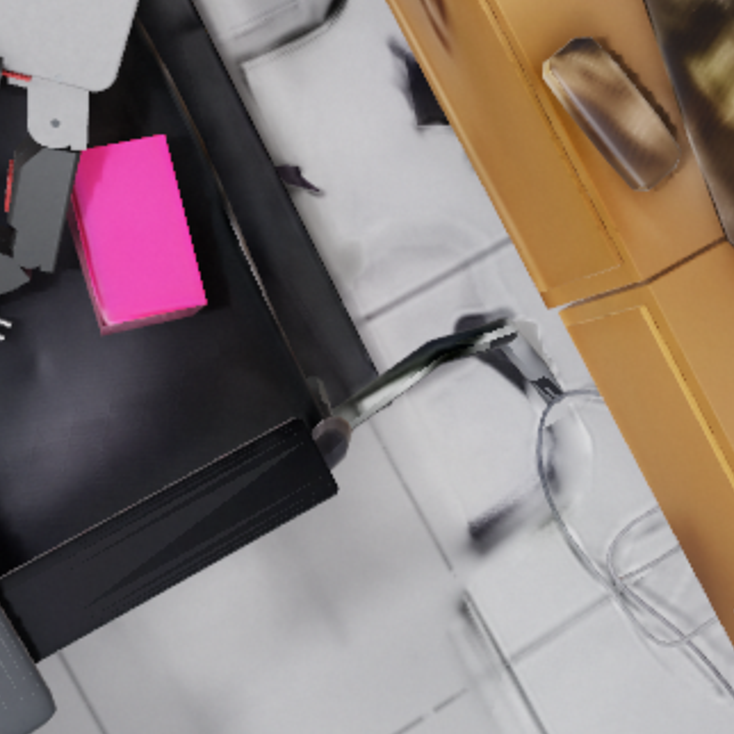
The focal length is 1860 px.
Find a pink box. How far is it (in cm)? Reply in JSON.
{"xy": [142, 217], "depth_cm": 126.7}
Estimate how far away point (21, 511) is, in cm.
130.0
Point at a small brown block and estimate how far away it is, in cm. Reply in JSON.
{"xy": [632, 147], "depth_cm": 112.9}
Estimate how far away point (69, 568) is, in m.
1.147
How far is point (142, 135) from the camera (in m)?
1.357
